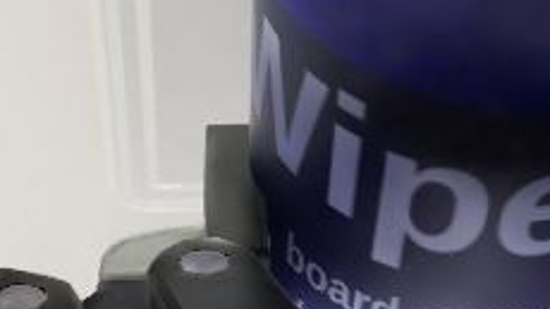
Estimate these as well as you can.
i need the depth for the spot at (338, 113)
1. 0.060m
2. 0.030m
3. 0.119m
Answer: 3
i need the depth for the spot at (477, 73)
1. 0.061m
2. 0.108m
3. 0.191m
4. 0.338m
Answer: 2
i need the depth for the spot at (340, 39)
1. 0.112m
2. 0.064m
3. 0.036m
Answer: 1
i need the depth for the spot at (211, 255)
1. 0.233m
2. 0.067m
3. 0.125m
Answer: 3
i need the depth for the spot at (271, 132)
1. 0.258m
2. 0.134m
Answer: 2
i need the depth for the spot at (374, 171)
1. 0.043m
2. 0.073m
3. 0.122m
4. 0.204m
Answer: 3
